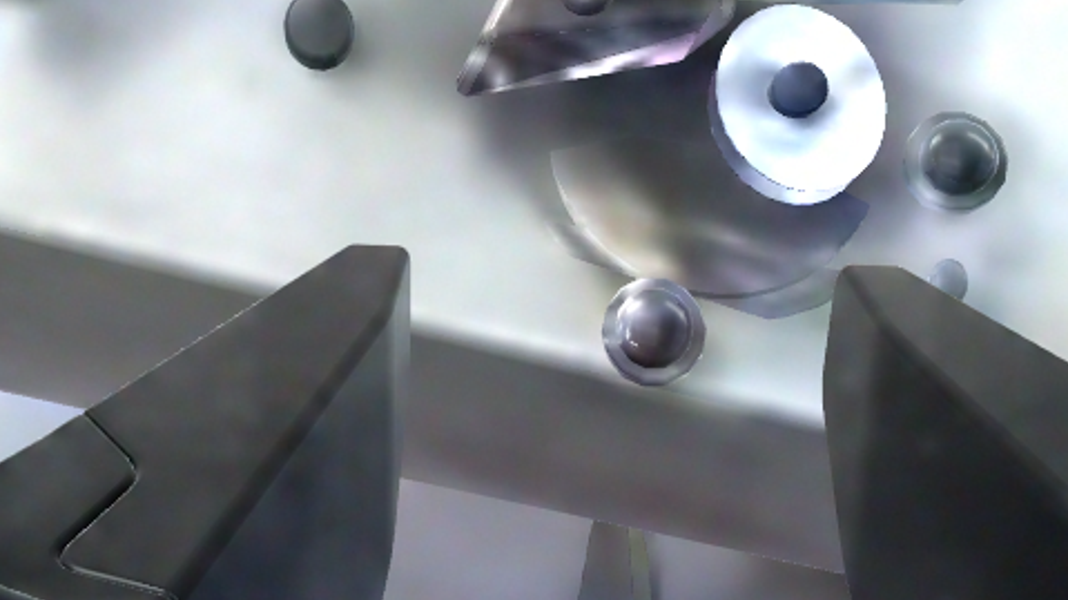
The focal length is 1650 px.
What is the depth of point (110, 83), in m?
0.191
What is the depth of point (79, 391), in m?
0.241
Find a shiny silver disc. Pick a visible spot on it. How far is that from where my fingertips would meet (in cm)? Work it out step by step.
Where the fingertips would meet: pixel (618, 330), depth ~ 11.3 cm
Shiny silver disc: pixel (759, 141), depth ~ 17.5 cm
Ahead = object depth - fingertip depth = 17.5 - 11.3 = 6.2 cm
Right of the fingertips ~ 1.8 cm
Down from the fingertips ~ -1.7 cm
Total distance = sqrt(ahead**2 + right**2 + down**2) = sqrt(6.2**2 + 1.8**2 + (-1.7)**2) = 6.7 cm
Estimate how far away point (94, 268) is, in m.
0.191
